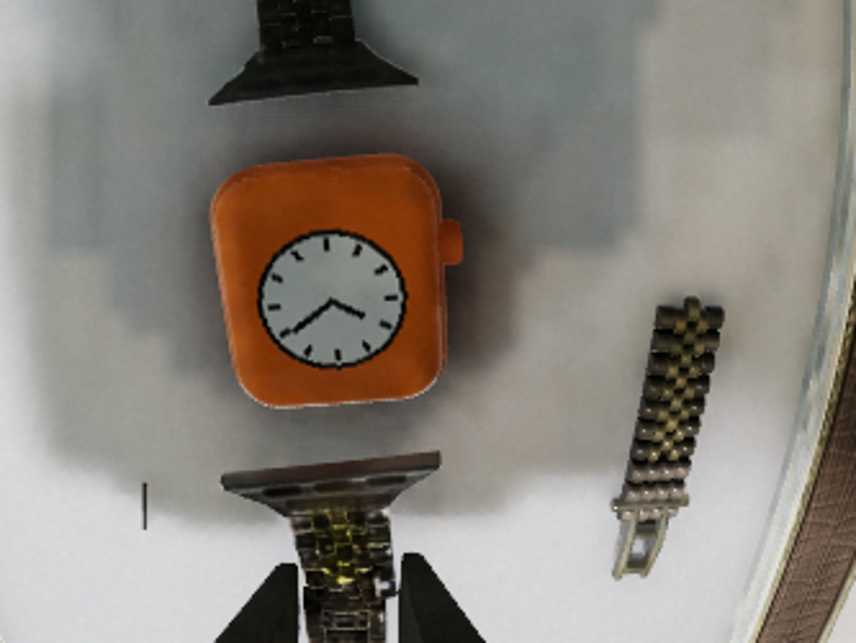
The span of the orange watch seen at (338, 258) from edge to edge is 3.4 centimetres.
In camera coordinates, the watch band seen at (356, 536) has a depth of 10.1 centimetres.
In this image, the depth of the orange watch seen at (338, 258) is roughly 10.2 centimetres.
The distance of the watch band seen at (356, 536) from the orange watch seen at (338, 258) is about 4.2 centimetres.
